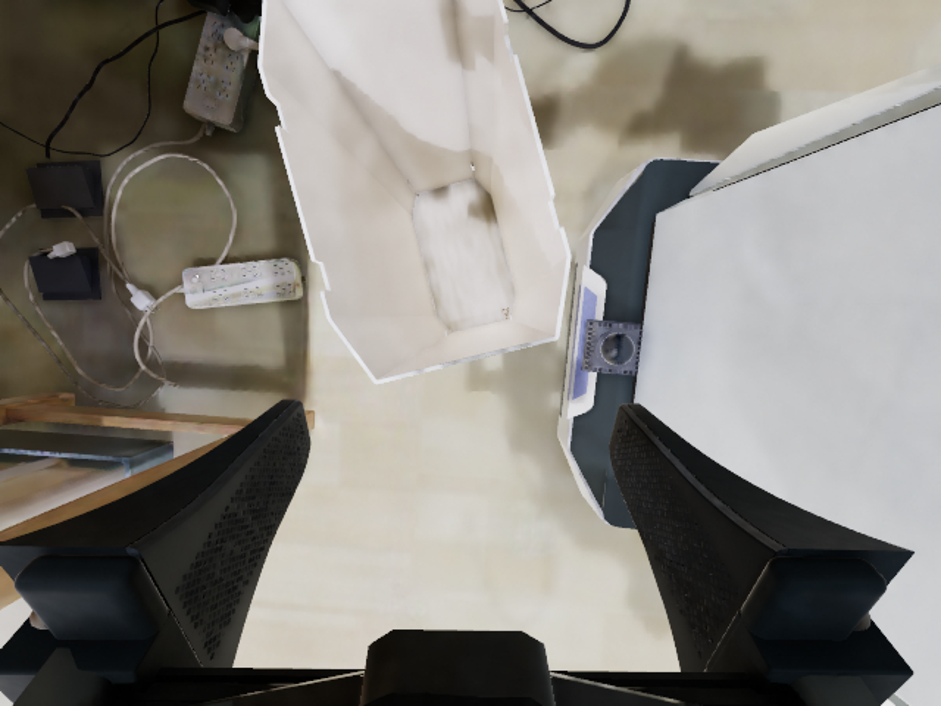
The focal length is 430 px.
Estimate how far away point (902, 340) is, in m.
0.240
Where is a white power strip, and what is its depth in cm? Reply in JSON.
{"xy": [258, 274], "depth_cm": 76.4}
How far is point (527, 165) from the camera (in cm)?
35.8
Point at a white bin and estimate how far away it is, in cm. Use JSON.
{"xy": [435, 243], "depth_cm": 76.2}
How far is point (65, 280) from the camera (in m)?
0.796
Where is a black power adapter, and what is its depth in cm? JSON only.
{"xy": [83, 283], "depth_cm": 79.8}
